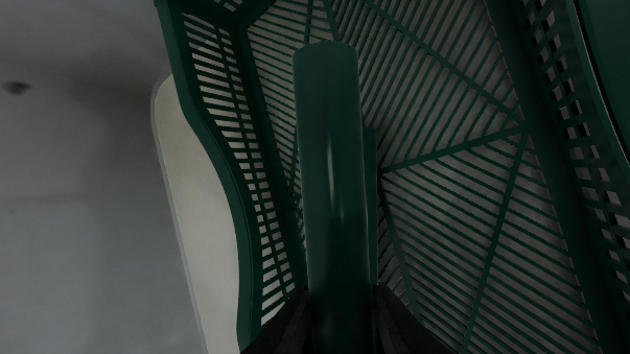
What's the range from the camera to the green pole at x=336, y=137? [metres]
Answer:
Roughly 0.065 metres from the viewpoint.
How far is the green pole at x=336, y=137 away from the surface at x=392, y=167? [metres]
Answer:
Straight line: 0.108 metres.
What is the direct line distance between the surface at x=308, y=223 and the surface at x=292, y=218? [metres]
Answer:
It's about 0.151 metres.
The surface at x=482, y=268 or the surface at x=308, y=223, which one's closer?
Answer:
Pretty sure it's the surface at x=308, y=223.
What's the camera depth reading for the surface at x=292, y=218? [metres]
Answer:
Estimated at 0.218 metres.
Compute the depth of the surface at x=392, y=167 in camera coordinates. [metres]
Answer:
It's roughly 0.161 metres from the lens.
